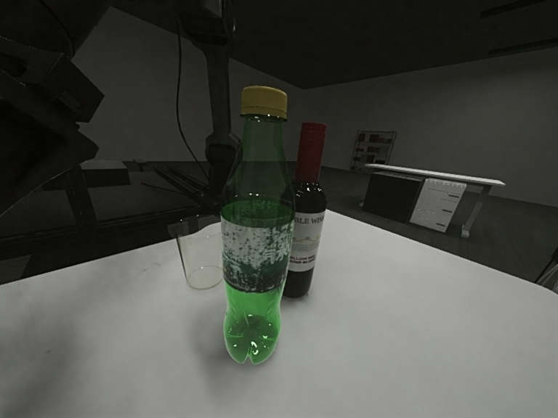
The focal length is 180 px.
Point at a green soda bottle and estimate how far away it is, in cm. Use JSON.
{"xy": [263, 163], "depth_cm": 11.7}
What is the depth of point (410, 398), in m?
0.166
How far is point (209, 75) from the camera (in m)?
0.402
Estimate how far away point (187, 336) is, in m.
0.199
